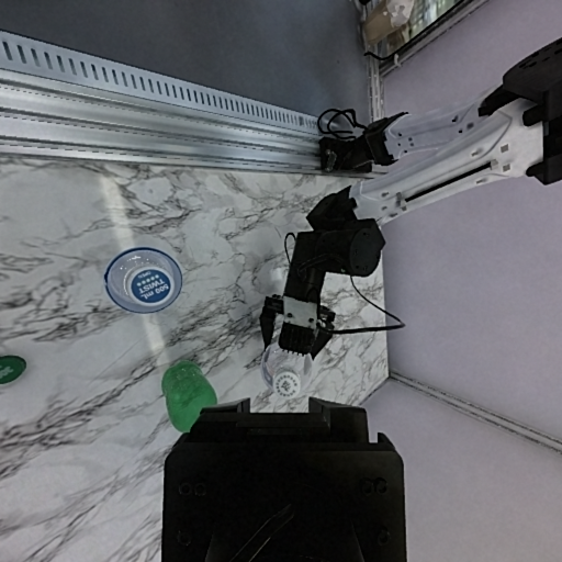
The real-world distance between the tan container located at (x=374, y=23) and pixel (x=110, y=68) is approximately 0.669 m.
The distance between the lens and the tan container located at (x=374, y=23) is 0.556 m.
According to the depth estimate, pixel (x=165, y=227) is 0.337 m from the camera.
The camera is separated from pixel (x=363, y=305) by 0.675 m.
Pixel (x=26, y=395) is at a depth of 0.264 m.
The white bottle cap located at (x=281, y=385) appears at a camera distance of 0.224 m.
